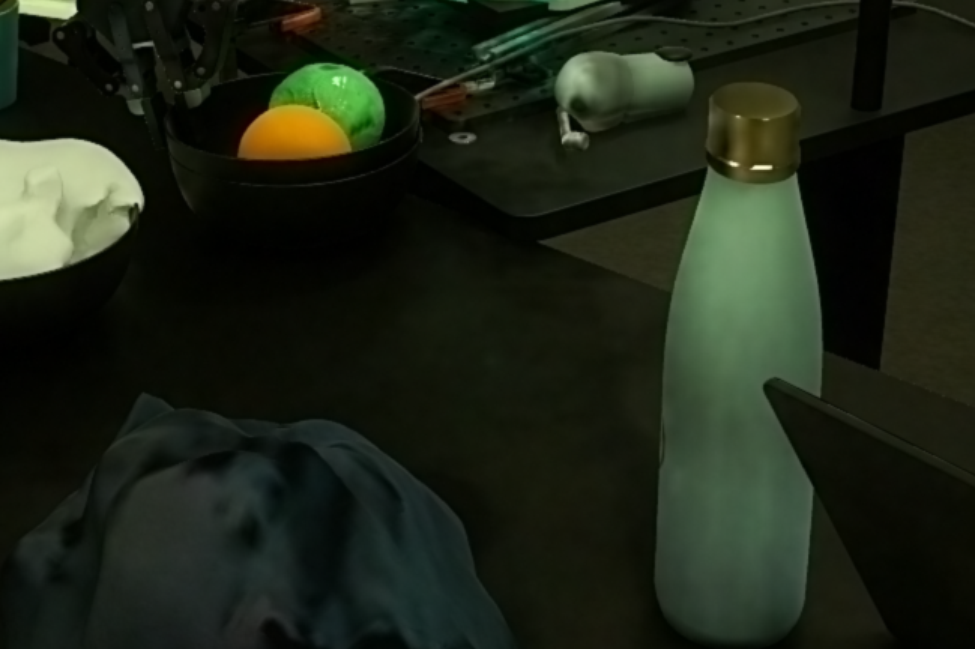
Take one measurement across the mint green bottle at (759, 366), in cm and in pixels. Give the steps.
Real size ≈ 6.4 cm
Opposite edges: (664, 363), (821, 369)
Apparent size = sqrt((821 - 664)^2 + (369 - 363)^2) = 157 px
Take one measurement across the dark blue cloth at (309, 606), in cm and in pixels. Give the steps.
Real size ≈ 22.0 cm
Opposite edges: (6, 557), (516, 640)
Apparent size = sqrt((516 - 6)^2 + (640 - 557)^2) = 517 px
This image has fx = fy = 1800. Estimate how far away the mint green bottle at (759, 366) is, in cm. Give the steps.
Distance from the camera = focal length * real size / apparent size = 1800 * 6.4 / 157 = 73.4 cm
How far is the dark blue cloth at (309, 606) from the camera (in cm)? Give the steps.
Distance from the camera = focal length * real size / apparent size = 1800 * 22.0 / 517 = 76.6 cm
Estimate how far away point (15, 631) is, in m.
0.763
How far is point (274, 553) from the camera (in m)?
0.710
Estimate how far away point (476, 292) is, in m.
1.134
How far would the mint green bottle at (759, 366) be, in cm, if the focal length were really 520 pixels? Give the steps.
Distance from the camera = focal length * real size / apparent size = 520 * 6.4 / 157 = 21.2 cm
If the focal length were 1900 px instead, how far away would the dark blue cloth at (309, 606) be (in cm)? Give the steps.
Distance from the camera = focal length * real size / apparent size = 1900 * 22.0 / 517 = 80.9 cm
